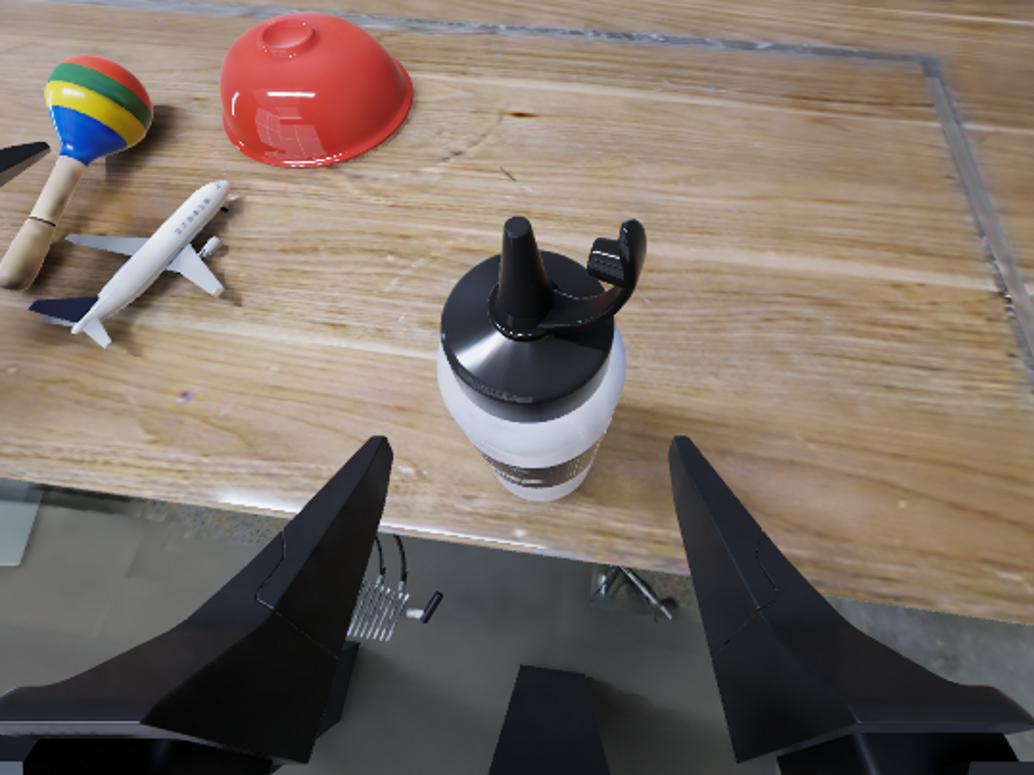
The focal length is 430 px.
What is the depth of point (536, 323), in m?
0.104
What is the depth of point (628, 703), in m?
0.919
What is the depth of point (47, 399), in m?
0.275
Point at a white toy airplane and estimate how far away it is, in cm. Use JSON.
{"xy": [185, 221], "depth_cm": 30.8}
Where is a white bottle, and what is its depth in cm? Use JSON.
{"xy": [549, 455], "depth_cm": 13.2}
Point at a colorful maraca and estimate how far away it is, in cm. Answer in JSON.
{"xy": [91, 108], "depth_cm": 32.4}
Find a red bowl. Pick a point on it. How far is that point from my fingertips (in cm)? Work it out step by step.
Where the fingertips would meet: pixel (529, 447), depth ≈ 13.2 cm
Red bowl: pixel (327, 112), depth ≈ 33.8 cm
Ahead = object depth - fingertip depth = 33.8 - 13.2 = 20.6 cm
Right of the fingertips ≈ -17.1 cm
Down from the fingertips ≈ -22.0 cm
Total distance = √(ahead² + right² + down²) = √(20.6² + (-17.1)² + (-22.0)²) = 34.7 cm
